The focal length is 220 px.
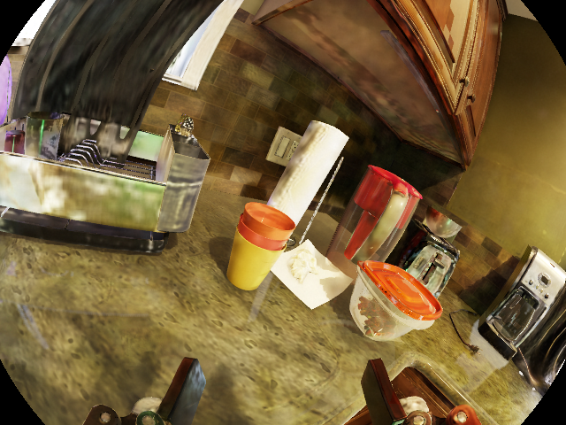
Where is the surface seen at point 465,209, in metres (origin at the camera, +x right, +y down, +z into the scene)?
(0.813, -0.014, 0.742)

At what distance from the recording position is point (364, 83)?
1.959ft

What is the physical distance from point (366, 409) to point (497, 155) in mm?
1085

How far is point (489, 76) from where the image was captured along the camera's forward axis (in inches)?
18.94

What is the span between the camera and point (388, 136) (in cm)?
94.1

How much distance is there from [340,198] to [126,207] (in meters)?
0.88

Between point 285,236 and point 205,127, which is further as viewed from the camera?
point 205,127

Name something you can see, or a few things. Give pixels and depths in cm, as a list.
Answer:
- white paper towel roll [330,139]: 41.5 cm
- silver coffee maker [522,269]: 39.0 cm
- steel bowl [450,228]: 45.9 cm
- dish rack [48,198]: 15.0 cm
- orange cup [276,227]: 34.2 cm
- white paper towel sheet [330,287]: 41.7 cm

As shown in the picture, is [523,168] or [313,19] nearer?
[313,19]

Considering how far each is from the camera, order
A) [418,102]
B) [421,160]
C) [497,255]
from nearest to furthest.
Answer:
[418,102]
[497,255]
[421,160]

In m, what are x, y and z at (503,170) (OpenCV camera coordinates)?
(0.960, -0.183, 0.597)

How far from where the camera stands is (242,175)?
0.67 metres

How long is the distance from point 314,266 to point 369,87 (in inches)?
23.31

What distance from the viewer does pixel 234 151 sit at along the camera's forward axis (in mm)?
613

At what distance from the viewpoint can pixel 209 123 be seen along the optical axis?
53.2 cm

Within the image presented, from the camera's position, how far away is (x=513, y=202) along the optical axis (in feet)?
1.83

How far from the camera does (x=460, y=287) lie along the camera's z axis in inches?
27.59

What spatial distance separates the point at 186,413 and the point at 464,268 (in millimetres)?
1062
